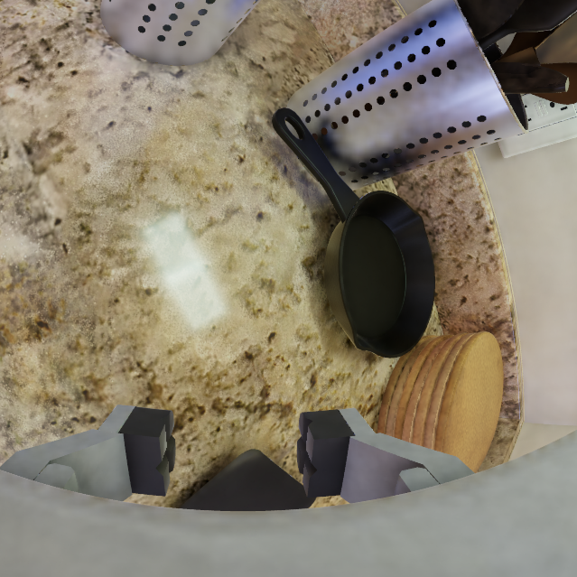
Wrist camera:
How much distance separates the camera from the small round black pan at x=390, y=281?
0.345 m
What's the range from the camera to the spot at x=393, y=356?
0.295 m
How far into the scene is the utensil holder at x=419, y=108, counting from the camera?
0.187 m
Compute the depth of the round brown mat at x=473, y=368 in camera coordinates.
0.304 m
